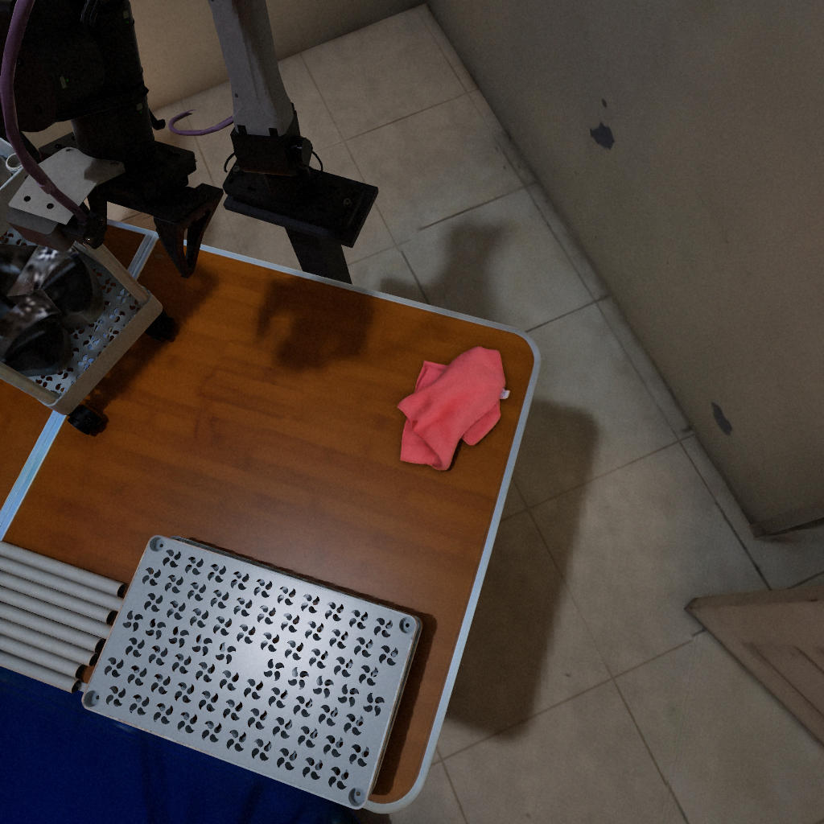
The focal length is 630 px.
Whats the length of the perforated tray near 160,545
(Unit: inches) Approximately 13 inches.
